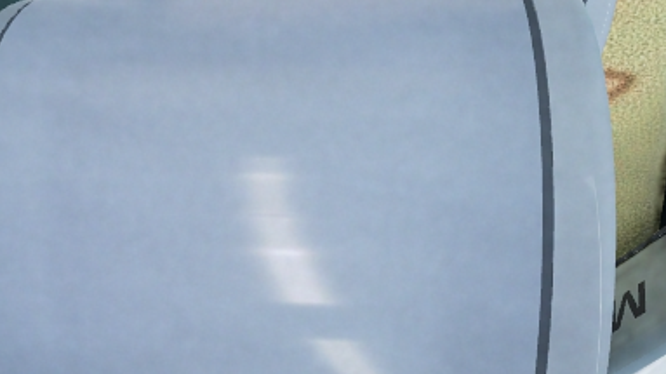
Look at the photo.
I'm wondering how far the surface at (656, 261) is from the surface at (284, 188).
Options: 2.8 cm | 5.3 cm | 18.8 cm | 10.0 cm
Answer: 18.8 cm
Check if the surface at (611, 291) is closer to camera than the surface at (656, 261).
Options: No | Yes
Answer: Yes
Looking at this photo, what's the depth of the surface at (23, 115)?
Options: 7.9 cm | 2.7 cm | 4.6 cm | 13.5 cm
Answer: 7.9 cm
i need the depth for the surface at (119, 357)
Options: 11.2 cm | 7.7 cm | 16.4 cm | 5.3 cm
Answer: 7.7 cm
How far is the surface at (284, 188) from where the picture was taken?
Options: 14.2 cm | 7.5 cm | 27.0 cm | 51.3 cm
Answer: 7.5 cm
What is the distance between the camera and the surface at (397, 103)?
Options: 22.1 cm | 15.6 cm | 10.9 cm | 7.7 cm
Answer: 7.7 cm
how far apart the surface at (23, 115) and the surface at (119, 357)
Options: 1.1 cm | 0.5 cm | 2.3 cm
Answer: 2.3 cm
